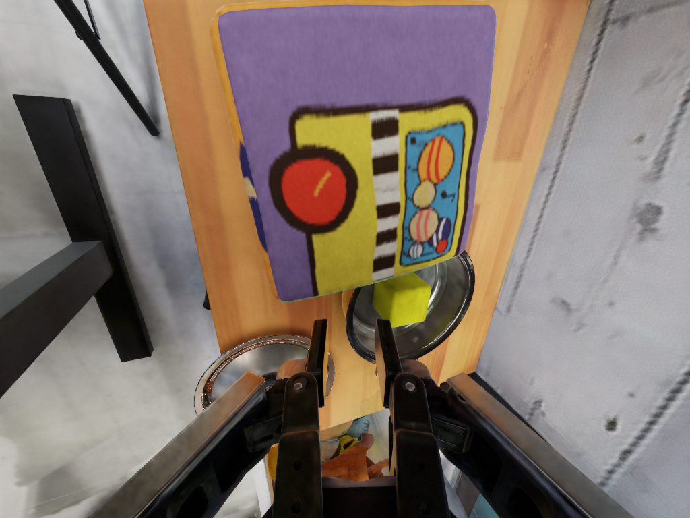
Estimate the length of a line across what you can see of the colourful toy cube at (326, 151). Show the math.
Physical size ≈ 7.6 cm
Edge pixels: (235, 151), (480, 151)
Apparent size = 480 − 235 = 245 px
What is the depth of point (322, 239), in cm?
8.3
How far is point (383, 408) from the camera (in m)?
0.268
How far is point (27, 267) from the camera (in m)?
0.585
